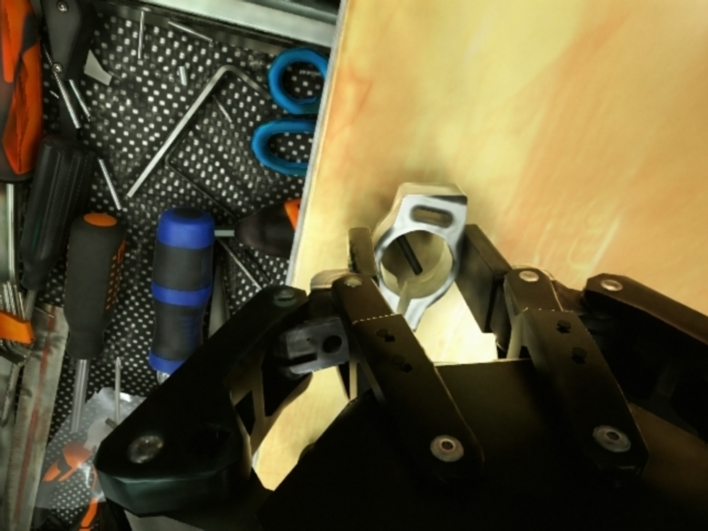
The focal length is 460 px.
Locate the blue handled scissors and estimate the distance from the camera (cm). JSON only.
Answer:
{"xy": [292, 56], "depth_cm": 24.7}

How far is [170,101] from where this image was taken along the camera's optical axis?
26.6cm

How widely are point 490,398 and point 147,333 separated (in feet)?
1.005

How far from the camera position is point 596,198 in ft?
0.574

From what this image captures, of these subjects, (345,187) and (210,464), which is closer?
(210,464)

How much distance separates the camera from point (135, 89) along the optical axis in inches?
10.31

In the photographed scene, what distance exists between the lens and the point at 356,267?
0.132m

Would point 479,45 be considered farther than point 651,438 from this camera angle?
Yes

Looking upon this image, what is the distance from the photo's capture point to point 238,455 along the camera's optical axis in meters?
0.072

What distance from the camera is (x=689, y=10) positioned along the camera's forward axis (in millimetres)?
148

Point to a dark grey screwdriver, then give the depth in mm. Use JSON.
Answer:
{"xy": [90, 300], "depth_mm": 286}

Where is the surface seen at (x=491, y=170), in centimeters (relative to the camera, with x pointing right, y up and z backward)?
(5.1, 3.5, -16.8)

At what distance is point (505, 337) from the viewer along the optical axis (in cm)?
12.7

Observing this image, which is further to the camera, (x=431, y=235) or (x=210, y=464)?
(x=431, y=235)

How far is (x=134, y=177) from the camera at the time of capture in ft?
0.931

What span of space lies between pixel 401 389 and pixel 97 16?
0.270m

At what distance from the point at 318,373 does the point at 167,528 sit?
0.132 meters

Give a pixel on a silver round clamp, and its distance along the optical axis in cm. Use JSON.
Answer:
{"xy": [405, 212], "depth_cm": 14.7}

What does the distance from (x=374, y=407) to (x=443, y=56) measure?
118mm

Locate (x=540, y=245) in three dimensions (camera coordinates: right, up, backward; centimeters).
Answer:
(7.4, 0.8, -18.3)
